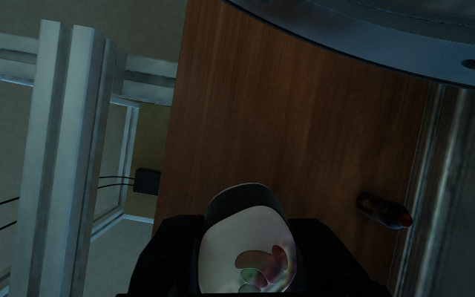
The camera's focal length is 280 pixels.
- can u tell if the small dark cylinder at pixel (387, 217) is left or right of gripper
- right
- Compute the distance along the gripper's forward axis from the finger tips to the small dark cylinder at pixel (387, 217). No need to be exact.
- 2 inches
